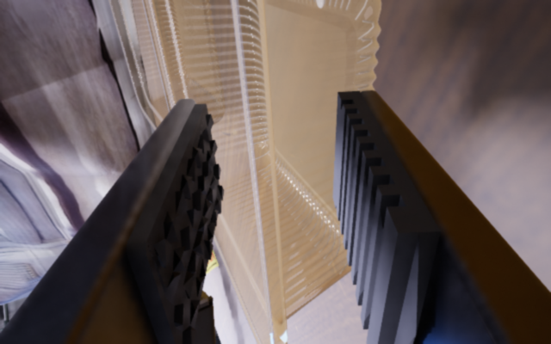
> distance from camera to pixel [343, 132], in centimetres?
Roughly 6.2 centimetres.
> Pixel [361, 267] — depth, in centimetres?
Roughly 5.2 centimetres.
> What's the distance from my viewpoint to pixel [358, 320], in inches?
Roughly 6.4 inches.
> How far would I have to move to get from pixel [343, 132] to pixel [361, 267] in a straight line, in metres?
Roughly 0.023 metres.
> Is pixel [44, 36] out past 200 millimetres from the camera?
Yep.
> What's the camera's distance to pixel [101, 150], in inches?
Roughly 27.3 inches.
